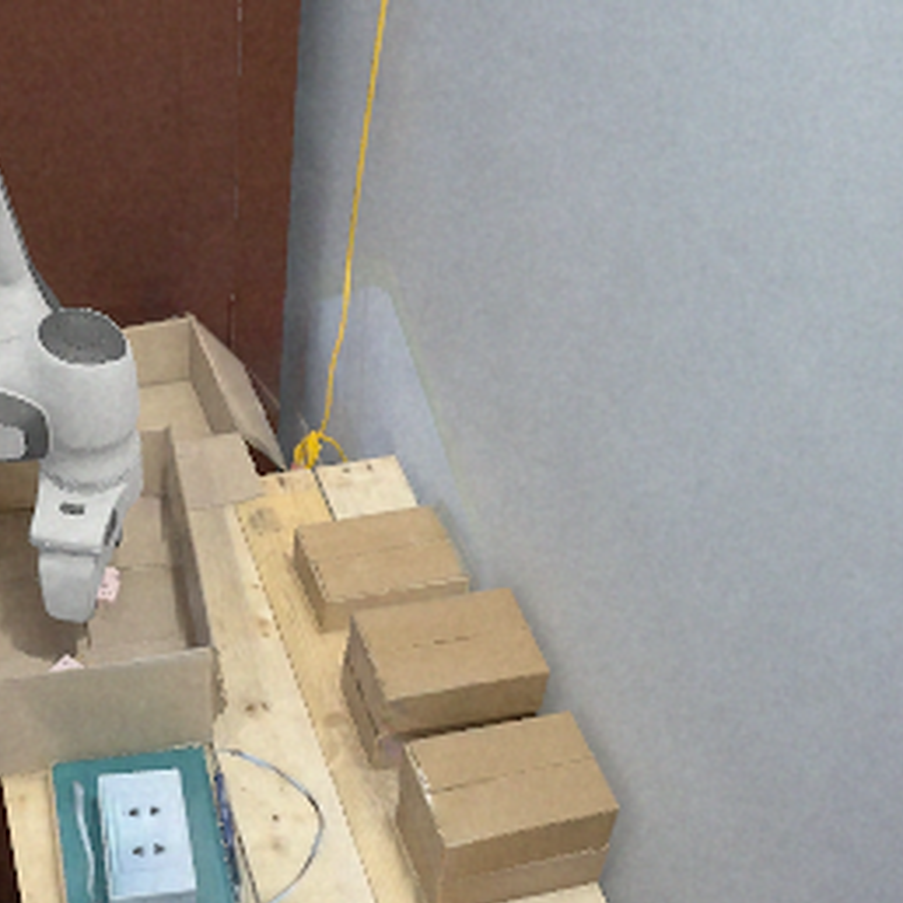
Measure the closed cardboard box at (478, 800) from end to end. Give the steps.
Actual span ~ 15.2 cm
Opposite edges: (412, 815), (601, 773)
Span in pixels = sqrt((601 - 412)**2 + (815 - 773)**2) = 194 px
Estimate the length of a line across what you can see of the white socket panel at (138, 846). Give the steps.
Actual span ~ 6.7 cm
Opposite edges: (105, 850), (188, 841)
Span in pixels = sqrt((188 - 105)**2 + (850 - 841)**2) = 83 px
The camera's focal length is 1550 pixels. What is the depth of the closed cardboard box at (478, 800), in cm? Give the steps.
Depth = focal length * actual span / span in pixels = 1550 * 15.2 / 194 = 121.4 cm
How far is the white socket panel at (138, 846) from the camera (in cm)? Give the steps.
Depth = focal length * actual span / span in pixels = 1550 * 6.7 / 83 = 125.1 cm
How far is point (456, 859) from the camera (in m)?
1.195
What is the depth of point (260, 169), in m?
1.689
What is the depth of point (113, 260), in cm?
172.4
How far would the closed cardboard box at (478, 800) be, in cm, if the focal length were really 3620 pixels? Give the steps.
Depth = focal length * actual span / span in pixels = 3620 * 15.2 / 194 = 283.6 cm
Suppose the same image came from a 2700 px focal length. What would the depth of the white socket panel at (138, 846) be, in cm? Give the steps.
Depth = focal length * actual span / span in pixels = 2700 * 6.7 / 83 = 218.0 cm
